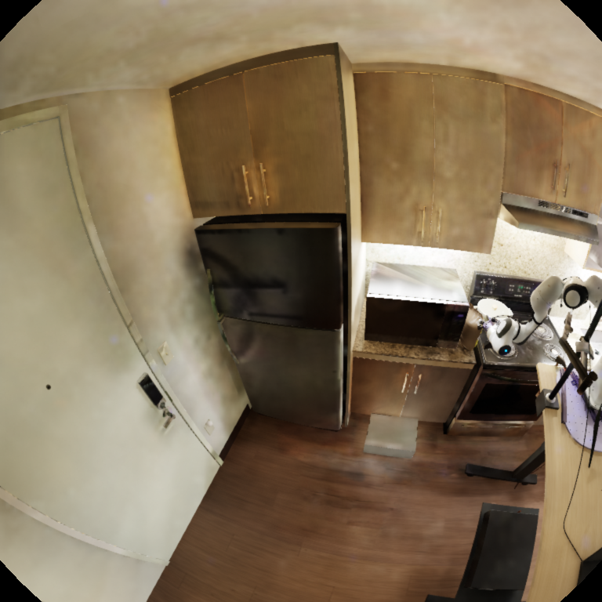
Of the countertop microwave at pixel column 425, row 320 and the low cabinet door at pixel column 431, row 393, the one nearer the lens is the countertop microwave.
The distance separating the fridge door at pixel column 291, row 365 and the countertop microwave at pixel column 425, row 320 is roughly 0.85 metres.
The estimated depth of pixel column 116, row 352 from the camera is 0.99 metres.
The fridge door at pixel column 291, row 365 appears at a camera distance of 1.65 metres.
